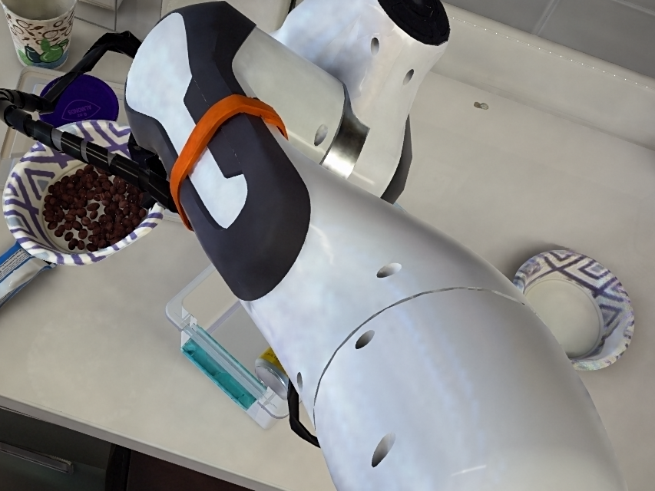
Question: the patterned dish at pixel x=26, y=212 vs the surface at x=230, y=151, which is further away
Answer: The patterned dish at pixel x=26, y=212.

Question: How far from the camera would you say the surface at x=600, y=468 is? (Unit: metres)
Answer: 0.349 meters.

Question: What distance separates the surface at x=620, y=285 from the camera? (Unit: metres)
Answer: 1.209 meters.

Question: What distance is the surface at x=42, y=10 from the camera at? (Unit: metres)
Answer: 1.215 meters.

